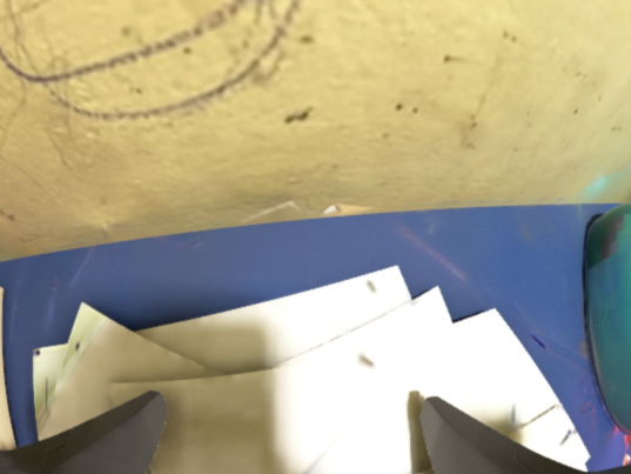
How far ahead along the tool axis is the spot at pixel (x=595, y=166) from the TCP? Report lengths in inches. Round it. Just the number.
2
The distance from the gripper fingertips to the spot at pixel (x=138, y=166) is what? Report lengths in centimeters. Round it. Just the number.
11
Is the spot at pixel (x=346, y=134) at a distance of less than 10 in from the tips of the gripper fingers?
Yes
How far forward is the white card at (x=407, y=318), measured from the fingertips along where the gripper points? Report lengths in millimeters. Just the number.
30
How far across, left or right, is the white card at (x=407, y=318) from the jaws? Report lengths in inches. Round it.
right 2
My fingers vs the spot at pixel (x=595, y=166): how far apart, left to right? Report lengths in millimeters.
right 202
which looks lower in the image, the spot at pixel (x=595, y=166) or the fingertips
The fingertips
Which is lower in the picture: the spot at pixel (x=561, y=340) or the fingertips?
The fingertips
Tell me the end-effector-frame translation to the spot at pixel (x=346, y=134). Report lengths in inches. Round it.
right 1, up 4, forward 2
